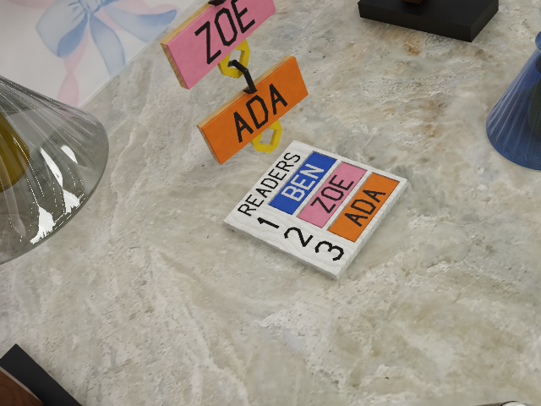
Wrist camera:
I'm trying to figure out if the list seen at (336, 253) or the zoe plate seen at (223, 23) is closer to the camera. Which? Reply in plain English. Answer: For the list seen at (336, 253) versus the zoe plate seen at (223, 23), closer to the camera is the zoe plate.
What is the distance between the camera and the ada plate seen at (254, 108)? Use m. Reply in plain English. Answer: Measured from the camera, the ada plate seen at (254, 108) is 0.436 metres away.
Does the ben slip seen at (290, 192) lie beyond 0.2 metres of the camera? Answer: Yes.
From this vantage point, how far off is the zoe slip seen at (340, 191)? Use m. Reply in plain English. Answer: From the viewpoint of this photo, the zoe slip seen at (340, 191) is 0.485 metres away.
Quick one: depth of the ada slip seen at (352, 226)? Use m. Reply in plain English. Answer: Measured from the camera, the ada slip seen at (352, 226) is 0.461 metres away.
